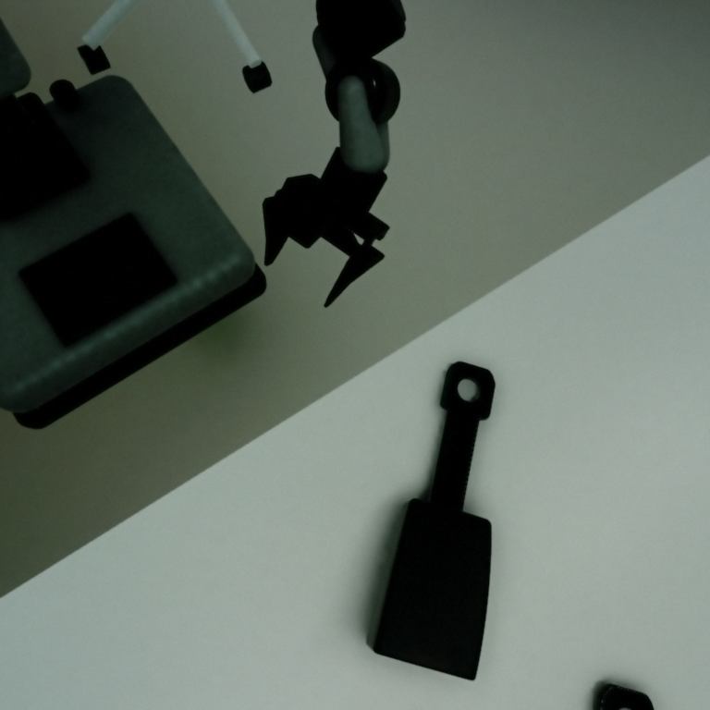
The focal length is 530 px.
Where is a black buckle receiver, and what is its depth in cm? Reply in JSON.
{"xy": [439, 625], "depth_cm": 24.5}
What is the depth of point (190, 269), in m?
0.89
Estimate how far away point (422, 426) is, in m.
0.30
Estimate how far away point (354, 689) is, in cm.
26.4
